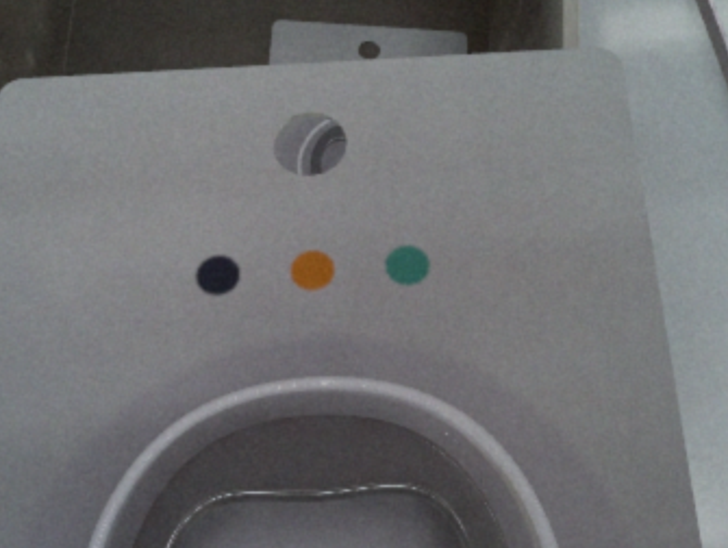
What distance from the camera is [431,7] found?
0.451 m

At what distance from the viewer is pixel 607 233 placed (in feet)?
0.418

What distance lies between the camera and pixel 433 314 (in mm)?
124

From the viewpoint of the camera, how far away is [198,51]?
0.437 m

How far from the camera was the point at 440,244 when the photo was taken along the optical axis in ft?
0.419

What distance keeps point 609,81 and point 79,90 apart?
61 mm

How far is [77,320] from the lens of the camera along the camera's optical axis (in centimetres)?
12.5

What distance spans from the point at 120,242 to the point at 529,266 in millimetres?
44

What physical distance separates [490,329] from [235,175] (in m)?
0.033

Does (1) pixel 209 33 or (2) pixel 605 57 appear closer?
(2) pixel 605 57

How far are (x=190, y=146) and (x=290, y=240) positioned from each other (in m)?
0.017

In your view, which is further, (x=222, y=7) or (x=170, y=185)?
(x=222, y=7)

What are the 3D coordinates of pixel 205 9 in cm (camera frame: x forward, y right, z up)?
(44.6, -5.9, 9.8)

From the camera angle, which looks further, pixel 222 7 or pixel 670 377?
pixel 222 7

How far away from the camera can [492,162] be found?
0.132m

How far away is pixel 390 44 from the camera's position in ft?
1.448

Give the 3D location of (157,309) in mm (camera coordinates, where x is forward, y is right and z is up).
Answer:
(125, -22, -4)

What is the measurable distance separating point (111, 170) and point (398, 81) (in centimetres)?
3.4

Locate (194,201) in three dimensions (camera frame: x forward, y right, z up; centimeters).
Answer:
(13.1, -1.9, 0.8)

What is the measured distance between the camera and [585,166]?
13.1 cm
